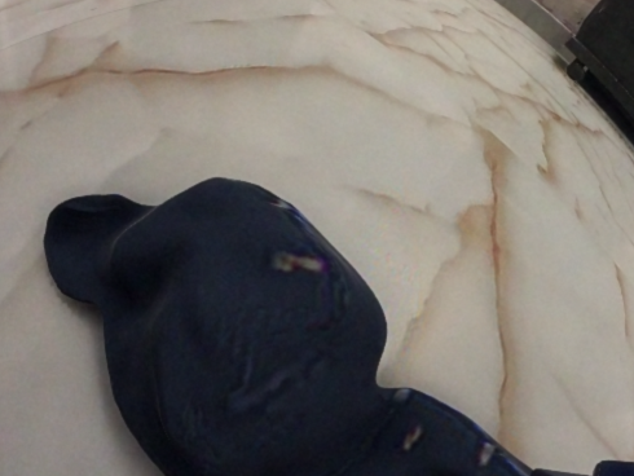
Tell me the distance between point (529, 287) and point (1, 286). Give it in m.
0.27 m

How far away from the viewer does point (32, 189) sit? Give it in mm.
125 mm

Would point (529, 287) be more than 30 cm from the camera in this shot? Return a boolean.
false

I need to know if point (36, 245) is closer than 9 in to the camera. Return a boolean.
true

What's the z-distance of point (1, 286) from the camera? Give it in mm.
101 mm

